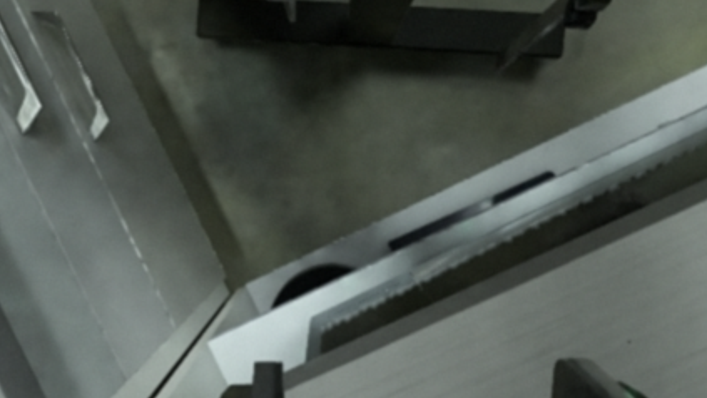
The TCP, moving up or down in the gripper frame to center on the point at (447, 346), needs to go 2.4 inches down.
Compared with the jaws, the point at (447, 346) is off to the right.
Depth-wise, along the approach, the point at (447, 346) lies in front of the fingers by 6.9 inches.
